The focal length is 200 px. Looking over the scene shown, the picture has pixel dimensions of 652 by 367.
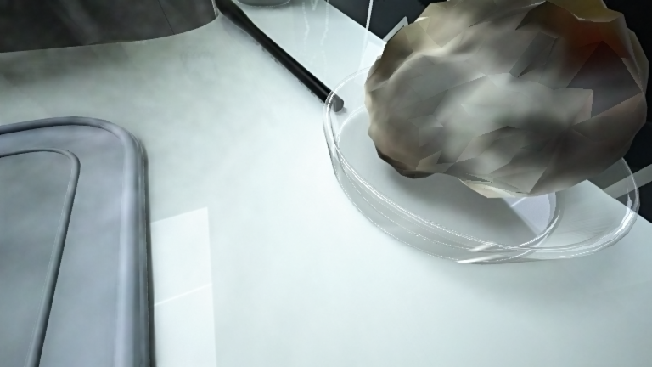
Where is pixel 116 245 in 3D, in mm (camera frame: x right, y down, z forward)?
(-66, 20, 64)

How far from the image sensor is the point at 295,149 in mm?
97

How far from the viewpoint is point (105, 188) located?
3.04 inches

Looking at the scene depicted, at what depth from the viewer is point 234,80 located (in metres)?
0.136

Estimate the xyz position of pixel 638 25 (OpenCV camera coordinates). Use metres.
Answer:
(0.108, -0.055, 0.071)

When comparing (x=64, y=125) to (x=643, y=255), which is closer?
(x=643, y=255)

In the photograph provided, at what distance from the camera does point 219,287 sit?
0.061 m

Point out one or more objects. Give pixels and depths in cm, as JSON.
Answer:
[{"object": "lumpy grey-brown mass", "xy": [509, 116], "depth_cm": 4.4}, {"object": "black utensil", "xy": [314, 87], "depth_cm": 12.1}]

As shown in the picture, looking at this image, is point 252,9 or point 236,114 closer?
point 236,114

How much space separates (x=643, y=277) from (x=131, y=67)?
0.895ft

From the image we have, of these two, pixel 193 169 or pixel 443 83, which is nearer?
pixel 443 83

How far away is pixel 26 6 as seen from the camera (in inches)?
18.73

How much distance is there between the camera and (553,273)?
0.218 ft

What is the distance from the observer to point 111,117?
0.107 metres

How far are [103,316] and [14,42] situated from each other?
0.765 metres

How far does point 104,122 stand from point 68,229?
0.183 feet

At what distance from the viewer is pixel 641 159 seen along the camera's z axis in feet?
0.255

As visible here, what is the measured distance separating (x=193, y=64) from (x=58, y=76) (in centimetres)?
7.9
